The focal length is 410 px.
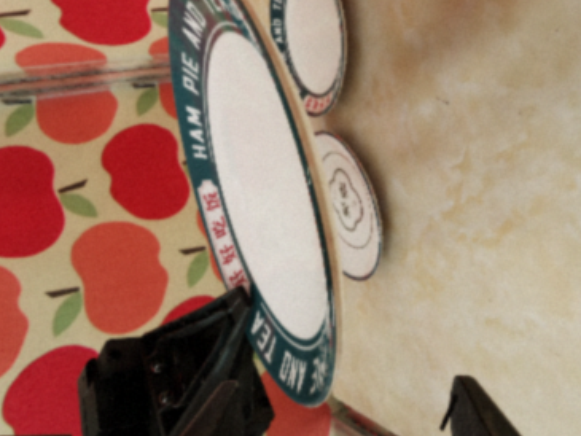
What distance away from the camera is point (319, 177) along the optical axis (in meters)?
0.098

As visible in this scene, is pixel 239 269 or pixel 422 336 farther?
pixel 422 336

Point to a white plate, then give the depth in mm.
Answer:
(218, 67), 188 mm

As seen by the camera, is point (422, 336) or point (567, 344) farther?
point (422, 336)

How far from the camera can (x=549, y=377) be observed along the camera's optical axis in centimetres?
28.1

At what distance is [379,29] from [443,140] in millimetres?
116

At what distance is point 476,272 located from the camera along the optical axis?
0.317 metres

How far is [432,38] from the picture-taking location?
282 millimetres

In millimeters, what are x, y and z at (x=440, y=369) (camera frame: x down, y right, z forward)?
(147, 154, 411)

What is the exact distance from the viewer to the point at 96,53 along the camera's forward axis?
0.750 metres

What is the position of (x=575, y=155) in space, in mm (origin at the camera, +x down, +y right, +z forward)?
(-36, 163, 209)

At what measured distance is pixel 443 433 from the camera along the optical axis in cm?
44.3

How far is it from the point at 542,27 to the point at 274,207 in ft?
0.593

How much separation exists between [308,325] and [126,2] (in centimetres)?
65.0

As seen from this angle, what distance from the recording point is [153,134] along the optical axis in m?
0.817

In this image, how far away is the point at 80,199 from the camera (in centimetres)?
76.4

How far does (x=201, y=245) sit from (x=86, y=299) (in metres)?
0.191
